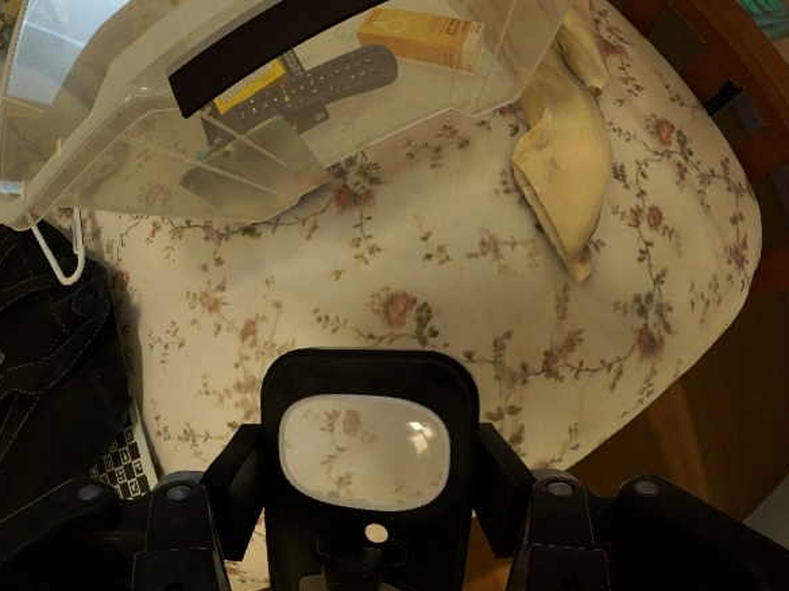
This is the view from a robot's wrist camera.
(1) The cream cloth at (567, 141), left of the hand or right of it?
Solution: right
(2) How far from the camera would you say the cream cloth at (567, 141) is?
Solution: 26.6 cm
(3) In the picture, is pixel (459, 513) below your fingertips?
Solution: yes
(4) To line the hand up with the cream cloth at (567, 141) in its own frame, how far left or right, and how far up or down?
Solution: 16.9 cm right and 16.6 cm up
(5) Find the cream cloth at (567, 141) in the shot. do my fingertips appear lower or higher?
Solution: lower
